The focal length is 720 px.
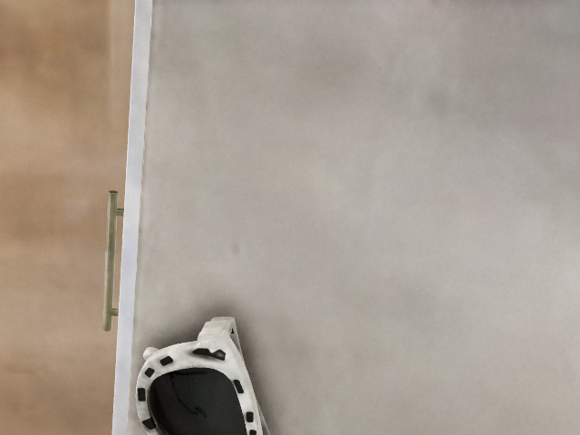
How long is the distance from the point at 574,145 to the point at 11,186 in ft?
2.422

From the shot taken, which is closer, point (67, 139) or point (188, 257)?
point (188, 257)

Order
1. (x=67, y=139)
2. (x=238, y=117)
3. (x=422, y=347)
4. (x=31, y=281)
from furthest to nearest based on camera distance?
(x=31, y=281)
(x=67, y=139)
(x=422, y=347)
(x=238, y=117)

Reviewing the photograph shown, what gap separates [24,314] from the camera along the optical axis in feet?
2.972

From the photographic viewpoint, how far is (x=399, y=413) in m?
0.278

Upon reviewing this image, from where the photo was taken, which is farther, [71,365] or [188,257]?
[71,365]

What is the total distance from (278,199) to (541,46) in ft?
0.327

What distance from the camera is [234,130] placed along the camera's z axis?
0.767 feet

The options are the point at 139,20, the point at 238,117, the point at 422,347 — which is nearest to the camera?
the point at 238,117

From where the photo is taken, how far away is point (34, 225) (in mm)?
867

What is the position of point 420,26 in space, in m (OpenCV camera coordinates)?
(0.042, -0.061, 0.229)

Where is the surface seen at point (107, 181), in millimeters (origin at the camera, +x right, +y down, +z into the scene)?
(-220, -43, 859)

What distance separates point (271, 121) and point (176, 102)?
0.103ft

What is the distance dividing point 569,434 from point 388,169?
13.8cm

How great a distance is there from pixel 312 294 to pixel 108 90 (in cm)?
63.1

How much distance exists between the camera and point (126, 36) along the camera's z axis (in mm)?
805

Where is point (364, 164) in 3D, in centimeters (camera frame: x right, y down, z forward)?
(2.5, -1.8, 24.3)

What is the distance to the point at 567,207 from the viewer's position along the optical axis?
0.256 metres

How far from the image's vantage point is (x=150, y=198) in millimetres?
238

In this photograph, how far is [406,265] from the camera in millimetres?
257

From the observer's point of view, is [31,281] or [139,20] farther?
[31,281]

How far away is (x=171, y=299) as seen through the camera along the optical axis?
0.252 meters

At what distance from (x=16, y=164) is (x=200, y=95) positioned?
67.9 centimetres
